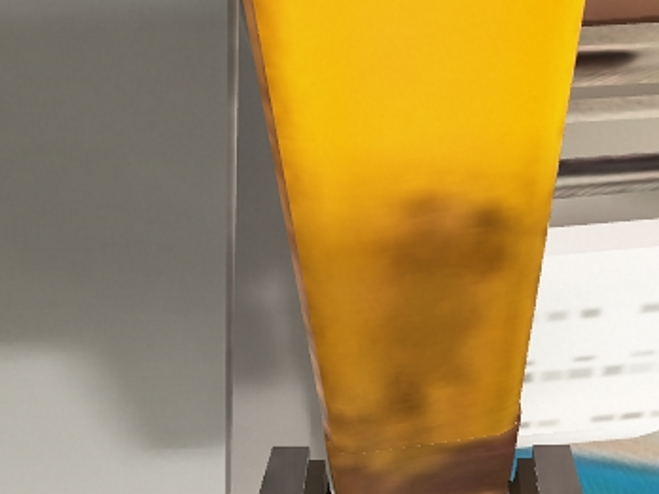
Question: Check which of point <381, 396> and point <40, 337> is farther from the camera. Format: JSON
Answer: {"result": "point <40, 337>"}

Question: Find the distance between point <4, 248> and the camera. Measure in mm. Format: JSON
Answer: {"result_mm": 126}

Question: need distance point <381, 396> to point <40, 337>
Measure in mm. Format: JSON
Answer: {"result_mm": 69}

